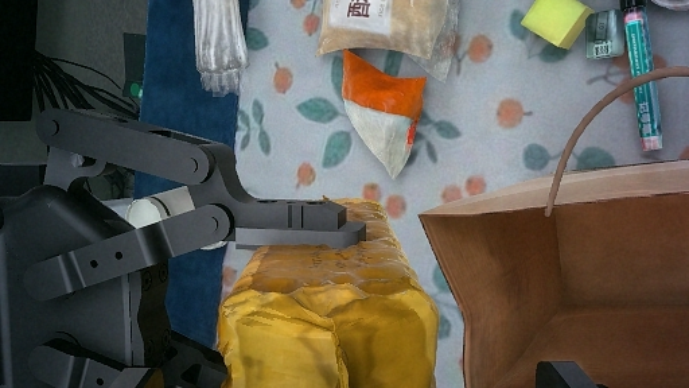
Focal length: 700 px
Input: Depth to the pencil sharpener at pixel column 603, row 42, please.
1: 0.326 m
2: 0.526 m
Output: 2
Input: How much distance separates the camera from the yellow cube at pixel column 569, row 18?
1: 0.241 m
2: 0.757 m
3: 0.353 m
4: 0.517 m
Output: 4
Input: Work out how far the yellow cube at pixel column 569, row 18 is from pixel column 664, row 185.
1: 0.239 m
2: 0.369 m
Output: 1
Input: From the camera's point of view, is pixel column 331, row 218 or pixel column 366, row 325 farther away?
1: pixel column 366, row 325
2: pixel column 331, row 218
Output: 2
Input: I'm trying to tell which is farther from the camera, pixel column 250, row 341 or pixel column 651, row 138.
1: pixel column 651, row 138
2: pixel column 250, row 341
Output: 1
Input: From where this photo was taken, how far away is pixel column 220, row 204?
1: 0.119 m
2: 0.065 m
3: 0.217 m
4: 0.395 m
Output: 3
